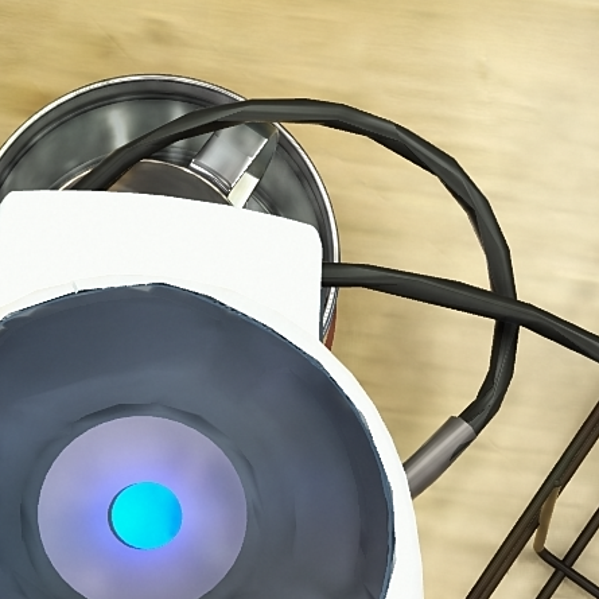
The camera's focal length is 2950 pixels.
The image puts the black wire rack at pixel column 588, row 432 at a depth of eighty-six centimetres.
The z-distance from the camera to the spot at pixel column 334, row 543 is forty centimetres.
Seen from the camera, the spot at pixel column 54, row 474 lies at a depth of forty centimetres.
